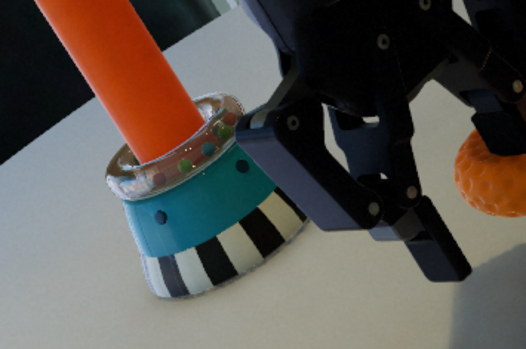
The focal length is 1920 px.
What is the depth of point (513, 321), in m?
0.790
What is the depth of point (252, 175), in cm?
99.6
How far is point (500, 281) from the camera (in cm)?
82.7
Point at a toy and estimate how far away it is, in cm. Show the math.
Location: (202, 213)
Endpoints: (187, 179), (216, 235)
Apparent size = sqrt((216 - 187)**2 + (235 - 179)**2) = 63 px
True size ~ 3.3 cm
Depth = focal length * true size / apparent size = 1920 * 3.3 / 63 = 100.6 cm
